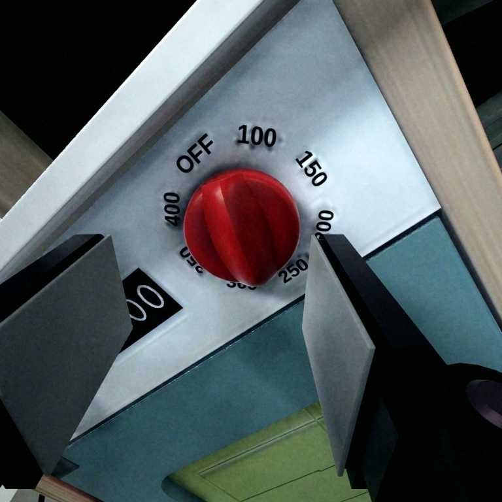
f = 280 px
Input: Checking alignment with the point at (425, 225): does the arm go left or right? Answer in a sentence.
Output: For the point at (425, 225), it's right.
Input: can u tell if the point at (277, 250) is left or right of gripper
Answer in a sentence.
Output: I'd say right.
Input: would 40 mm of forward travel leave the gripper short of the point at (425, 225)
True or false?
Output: False
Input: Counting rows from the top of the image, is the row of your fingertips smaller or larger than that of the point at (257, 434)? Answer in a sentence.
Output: The row number is smaller for the fingertips.
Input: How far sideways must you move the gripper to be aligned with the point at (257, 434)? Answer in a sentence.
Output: My estimate is 13 mm right.
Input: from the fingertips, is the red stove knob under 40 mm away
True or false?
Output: True
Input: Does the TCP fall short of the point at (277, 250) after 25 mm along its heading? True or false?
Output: False
